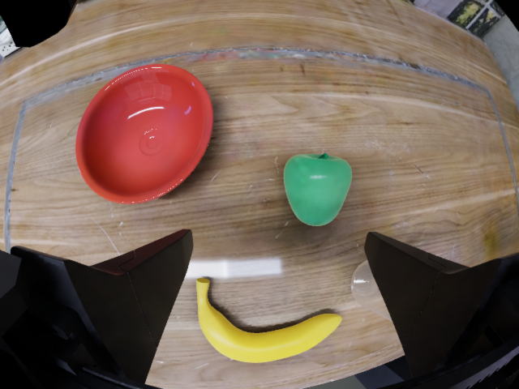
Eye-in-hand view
(1) Looking at the green apple, how wide is it (centimetres)?
Solution: Looks like 6cm.
(2) From the camera, how far is the red bowl (centimetres)?
Solution: It's roughly 26cm from the lens.
(3) What distance separates the green apple @ (314, 205) from the banana @ (243, 344) (centimetres)?
Solution: The distance is about 16cm.
(4) From the camera, how far is the banana (centimetres)?
Solution: 21cm from the camera.
